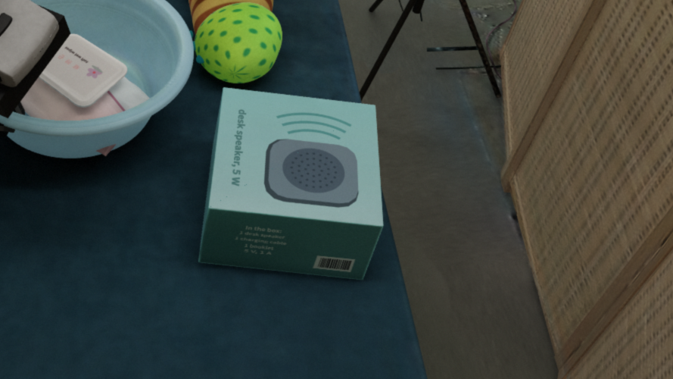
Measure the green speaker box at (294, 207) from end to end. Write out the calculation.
Real size ~ 18.2 cm
Edge pixels: (287, 272), (307, 97)
Size in the image = sqrt((307 - 287)**2 + (272 - 97)**2) = 176 px
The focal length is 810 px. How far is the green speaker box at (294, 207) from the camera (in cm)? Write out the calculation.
Distance = focal length * real size / size in the image = 810 * 18.2 / 176 = 83.8 cm
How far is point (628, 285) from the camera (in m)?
1.405
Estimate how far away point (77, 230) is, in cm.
79.6
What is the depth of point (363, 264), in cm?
78.9
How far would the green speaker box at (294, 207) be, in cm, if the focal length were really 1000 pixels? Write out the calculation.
Distance = focal length * real size / size in the image = 1000 * 18.2 / 176 = 103.4 cm
